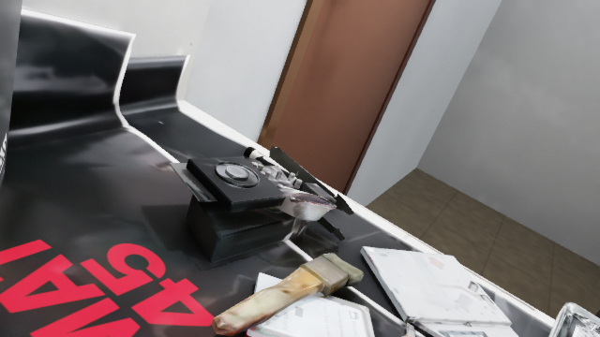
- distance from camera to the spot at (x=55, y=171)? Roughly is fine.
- 0.44 m.
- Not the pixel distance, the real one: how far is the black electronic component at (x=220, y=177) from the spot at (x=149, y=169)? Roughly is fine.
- 0.11 m.
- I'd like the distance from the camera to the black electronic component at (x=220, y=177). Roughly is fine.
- 0.44 m.
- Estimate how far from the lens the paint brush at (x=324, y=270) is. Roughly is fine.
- 0.42 m.
